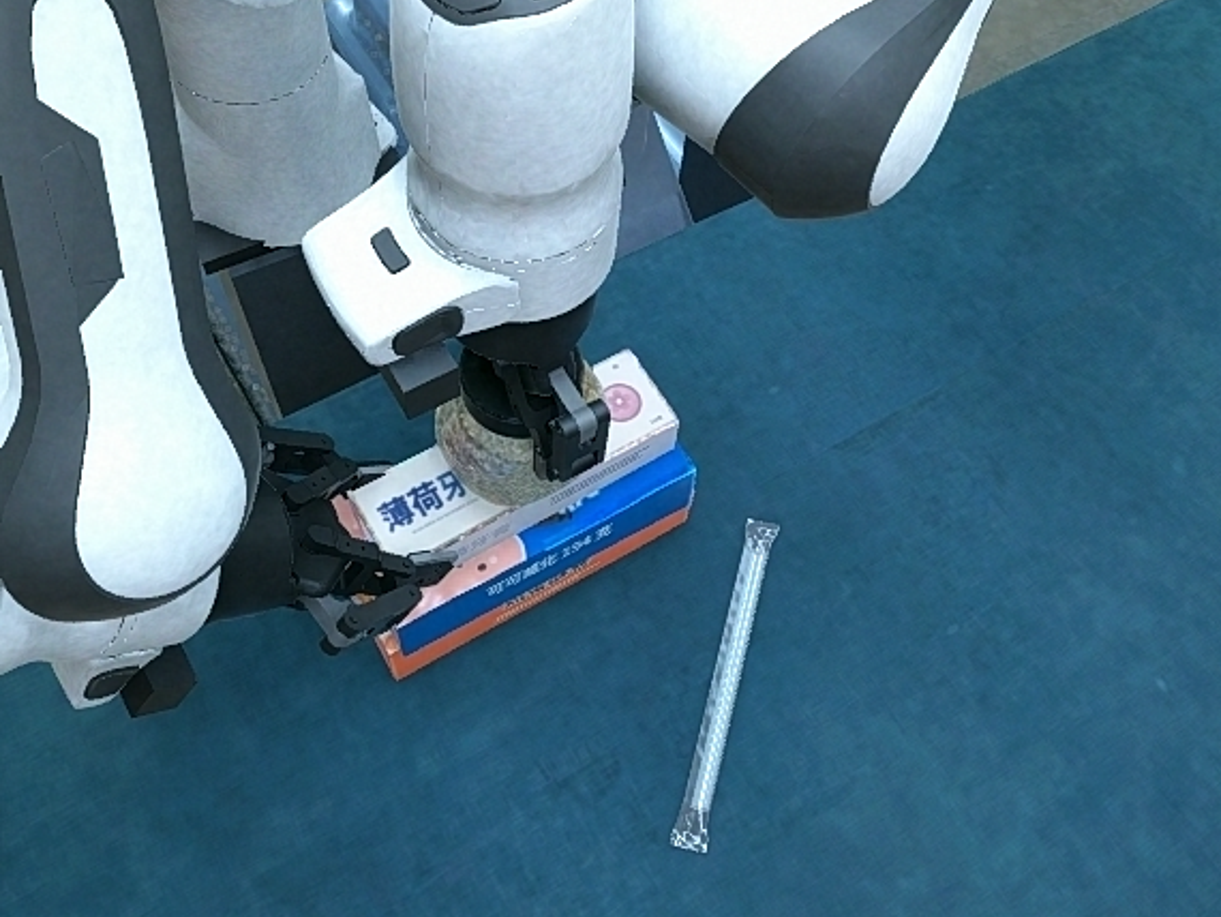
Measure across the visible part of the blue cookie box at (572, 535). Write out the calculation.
Physical size ≈ 21.0 cm
Endpoints: (394, 638), (693, 466)
Size in the image = √((693 − 394)² + (638 − 466)²) = 345 px
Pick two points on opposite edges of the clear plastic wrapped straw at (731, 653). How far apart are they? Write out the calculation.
Physical size ≈ 22.7 cm
Endpoints: (687, 848), (761, 521)
Size in the image = √((761 − 687)² + (848 − 521)²) = 335 px
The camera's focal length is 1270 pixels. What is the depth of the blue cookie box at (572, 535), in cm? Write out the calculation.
Distance = focal length × physical size ÷ size in the image = 1270 × 21.0 ÷ 345 = 77.3 cm
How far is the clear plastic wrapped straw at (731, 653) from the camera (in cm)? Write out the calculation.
Distance = focal length × physical size ÷ size in the image = 1270 × 22.7 ÷ 335 = 86.1 cm
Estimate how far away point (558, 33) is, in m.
0.41
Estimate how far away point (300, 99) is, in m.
0.87
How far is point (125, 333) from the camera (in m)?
0.41
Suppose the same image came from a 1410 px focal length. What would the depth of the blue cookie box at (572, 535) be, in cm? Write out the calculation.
Distance = focal length × physical size ÷ size in the image = 1410 × 21.0 ÷ 345 = 85.8 cm
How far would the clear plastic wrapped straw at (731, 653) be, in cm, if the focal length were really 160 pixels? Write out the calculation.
Distance = focal length × physical size ÷ size in the image = 160 × 22.7 ÷ 335 = 10.8 cm
